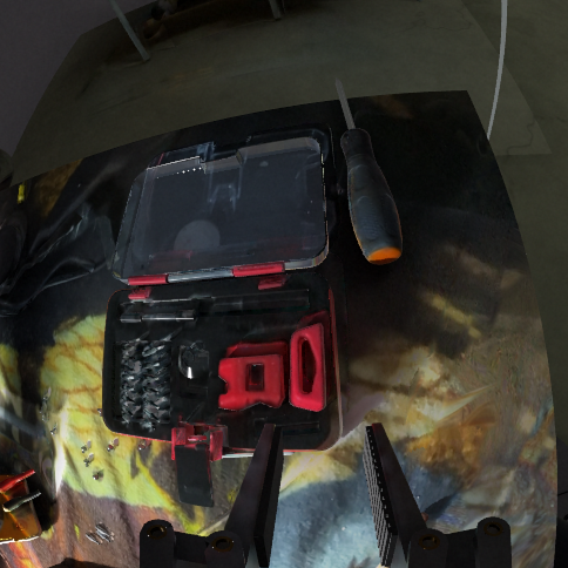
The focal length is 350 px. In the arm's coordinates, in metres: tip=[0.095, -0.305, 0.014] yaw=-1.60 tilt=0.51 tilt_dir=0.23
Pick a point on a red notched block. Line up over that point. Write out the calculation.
Red notched block: at (261, 383)
Where the gripper would land: (331, 434)
Gap right in the picture ~ -0.039 m
Gap up in the picture ~ 0.029 m
Picture right, in the arm's axes = (cos(yaw), sin(yaw)) = (cos(-1.60), sin(-1.60)) = (-0.029, -1.000)
Picture up, in the arm's axes = (-sin(yaw), cos(yaw)) = (1.000, -0.029)
Move = gap right * picture right + gap up * picture up = -0.039 * (-0.029, -1.000) + 0.029 * (1.000, -0.029) = (0.030, 0.038) m
Goal = tip + move = (0.095, -0.305) + (0.030, 0.038) = (0.125, -0.267) m
Length of the move = sqrt(0.030**2 + 0.038**2) = 0.048 m
Lined up to begin with (within 0.02 m)? 0.048 >= 0.02, so no
